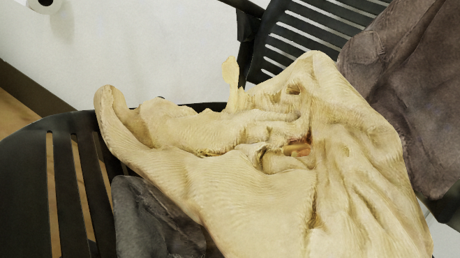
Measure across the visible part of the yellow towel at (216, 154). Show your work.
True span: about 37.0 cm
Opposite edges: (112, 154), (402, 154)
Span in the image = 402 - 112 = 290 px
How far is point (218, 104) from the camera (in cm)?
57.2
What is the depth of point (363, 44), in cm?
40.3
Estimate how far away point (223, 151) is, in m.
0.391
